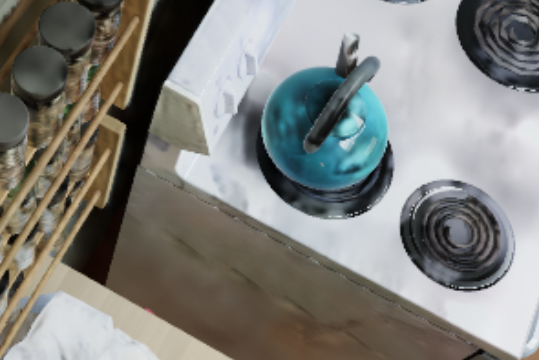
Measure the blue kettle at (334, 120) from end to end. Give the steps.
True size ≈ 18.8 cm
Endpoints: (297, 71), (372, 171)
Apparent size = √((372 − 297)² + (171 − 71)²) = 125 px
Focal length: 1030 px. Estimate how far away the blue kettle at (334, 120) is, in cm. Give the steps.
Depth = focal length × true size ÷ apparent size = 1030 × 18.8 ÷ 125 = 154.9 cm
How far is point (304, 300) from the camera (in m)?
1.723
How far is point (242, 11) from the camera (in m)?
1.461
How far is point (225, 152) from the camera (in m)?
1.620
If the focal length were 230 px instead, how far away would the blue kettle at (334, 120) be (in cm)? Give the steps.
Depth = focal length × true size ÷ apparent size = 230 × 18.8 ÷ 125 = 34.6 cm
